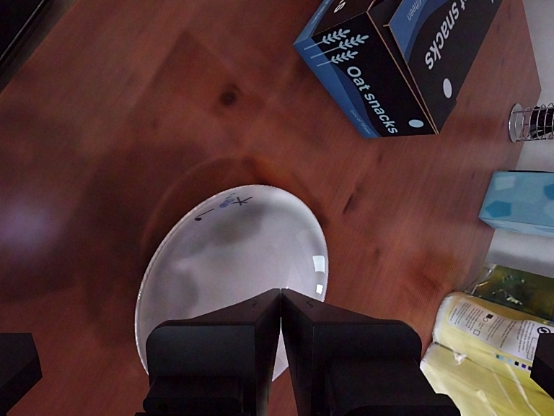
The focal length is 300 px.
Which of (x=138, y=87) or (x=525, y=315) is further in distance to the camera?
(x=525, y=315)

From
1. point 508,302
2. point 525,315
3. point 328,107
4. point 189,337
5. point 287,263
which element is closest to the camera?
point 189,337

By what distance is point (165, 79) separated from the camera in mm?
218

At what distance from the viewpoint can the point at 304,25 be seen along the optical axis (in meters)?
0.288

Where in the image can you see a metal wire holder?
[516, 114]

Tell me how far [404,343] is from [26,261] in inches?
8.38

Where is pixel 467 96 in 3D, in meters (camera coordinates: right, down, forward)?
(0.329, -0.192, 0.518)

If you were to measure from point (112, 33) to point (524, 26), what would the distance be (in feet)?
2.690

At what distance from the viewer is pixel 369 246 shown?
15.62 inches

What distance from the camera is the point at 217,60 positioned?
0.240 metres

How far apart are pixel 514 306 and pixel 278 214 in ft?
1.672

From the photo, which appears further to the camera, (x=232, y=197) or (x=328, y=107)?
(x=328, y=107)

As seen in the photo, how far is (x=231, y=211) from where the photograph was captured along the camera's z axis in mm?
250

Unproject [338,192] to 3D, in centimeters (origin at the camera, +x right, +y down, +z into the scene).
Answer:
(7.1, -1.8, 34.7)

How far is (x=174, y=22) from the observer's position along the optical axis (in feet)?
0.712

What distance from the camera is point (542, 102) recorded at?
76.9cm

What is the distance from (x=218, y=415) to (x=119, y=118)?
19.4 centimetres

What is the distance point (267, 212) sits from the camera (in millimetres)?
270
